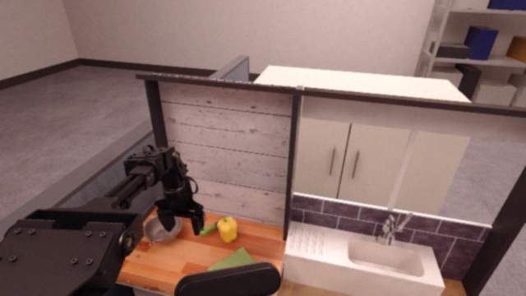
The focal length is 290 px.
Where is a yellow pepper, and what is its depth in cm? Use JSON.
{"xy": [223, 224], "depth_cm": 72.9}
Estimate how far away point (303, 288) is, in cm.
72.7
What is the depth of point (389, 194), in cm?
131.4
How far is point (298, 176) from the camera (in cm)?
138.6
